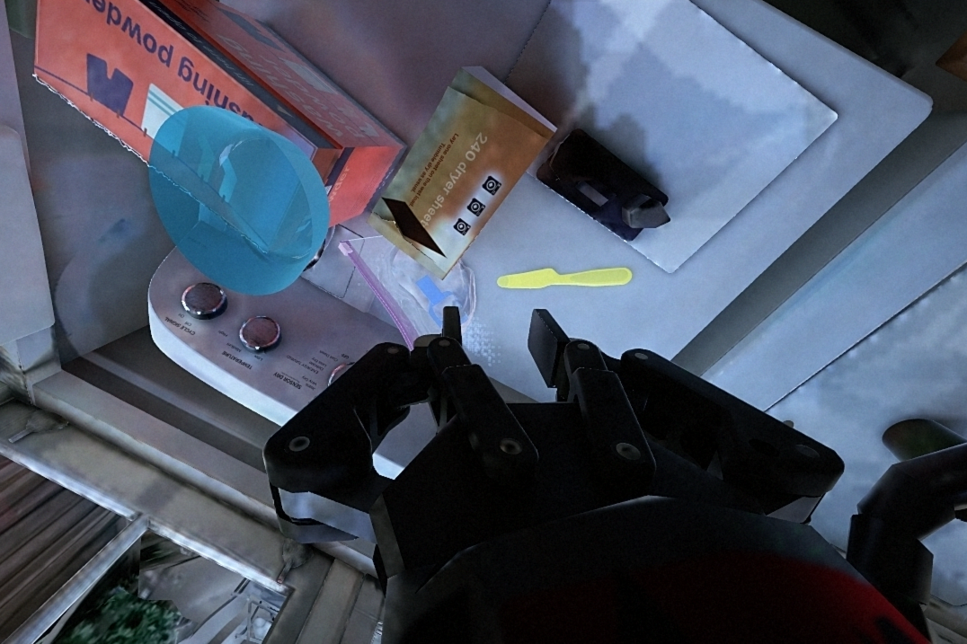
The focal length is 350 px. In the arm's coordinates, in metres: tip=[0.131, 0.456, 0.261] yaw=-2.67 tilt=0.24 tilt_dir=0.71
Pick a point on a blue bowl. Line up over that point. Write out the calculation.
Blue bowl: at (261, 189)
Going straight down, the gripper lands at: (514, 213)
Error right in the picture ≈ -0.191 m
Error up in the picture ≈ 0.040 m
Picture right, in the arm's axes = (cos(yaw), sin(yaw)) = (cos(-2.67), sin(-2.67)) = (-0.891, -0.454)
Picture up, in the arm's axes = (-sin(yaw), cos(yaw)) = (0.454, -0.891)
Move = error right × picture right + error up × picture up = -0.191 × (-0.891, -0.454) + 0.040 × (0.454, -0.891) = (0.188, 0.051) m
Goal = tip + move = (0.131, 0.456) + (0.188, 0.051) = (0.319, 0.507) m
Distance to move = √(0.188² + 0.051²) = 0.195 m
Lined up before the move (within 0.02 m)? 0.195 ≥ 0.02, so no
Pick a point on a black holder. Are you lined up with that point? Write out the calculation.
Black holder: at (624, 208)
Going straight down, the gripper lands at: (514, 213)
Error right in the picture ≈ 0.120 m
Error up in the picture ≈ 0.021 m
Picture right, in the arm's axes = (cos(yaw), sin(yaw)) = (cos(-2.67), sin(-2.67)) = (-0.891, -0.454)
Picture up, in the arm's axes = (-sin(yaw), cos(yaw)) = (0.454, -0.891)
Move = error right × picture right + error up × picture up = 0.120 × (-0.891, -0.454) + 0.021 × (0.454, -0.891) = (-0.097, -0.073) m
Goal = tip + move = (0.131, 0.456) + (-0.097, -0.073) = (0.034, 0.383) m
Distance to move = √((-0.097)² + (-0.073)²) = 0.121 m
Lined up (within 0.02 m)? 0.121 ≥ 0.02, so no
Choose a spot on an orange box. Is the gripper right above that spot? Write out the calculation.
Orange box: at (462, 129)
Going straight down, the gripper lands at: (514, 213)
Error right in the picture ≈ -0.053 m
Error up in the picture ≈ 0.089 m
Picture right, in the arm's axes = (cos(yaw), sin(yaw)) = (cos(-2.67), sin(-2.67)) = (-0.891, -0.454)
Picture up, in the arm's axes = (-sin(yaw), cos(yaw)) = (0.454, -0.891)
Move = error right × picture right + error up × picture up = -0.053 × (-0.891, -0.454) + 0.089 × (0.454, -0.891) = (0.088, -0.055) m
Goal = tip + move = (0.131, 0.456) + (0.088, -0.055) = (0.219, 0.401) m
Distance to move = √(0.088² + (-0.055)²) = 0.104 m
Lined up (within 0.02 m)? 0.104 ≥ 0.02, so no
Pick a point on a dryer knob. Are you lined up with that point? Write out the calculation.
Dryer knob: at (264, 338)
Going straight down, the gripper lands at: (514, 213)
Error right in the picture ≈ -0.306 m
Error up in the picture ≈ -0.168 m
Picture right, in the arm's axes = (cos(yaw), sin(yaw)) = (cos(-2.67), sin(-2.67)) = (-0.891, -0.454)
Picture up, in the arm's axes = (-sin(yaw), cos(yaw)) = (0.454, -0.891)
Move = error right × picture right + error up × picture up = -0.306 × (-0.891, -0.454) + (-0.168) × (0.454, -0.891) = (0.196, 0.289) m
Goal = tip + move = (0.131, 0.456) + (0.196, 0.289) = (0.327, 0.745) m
Distance to move = √(0.196² + 0.289²) = 0.349 m
Lined up (within 0.02 m)? 0.349 ≥ 0.02, so no
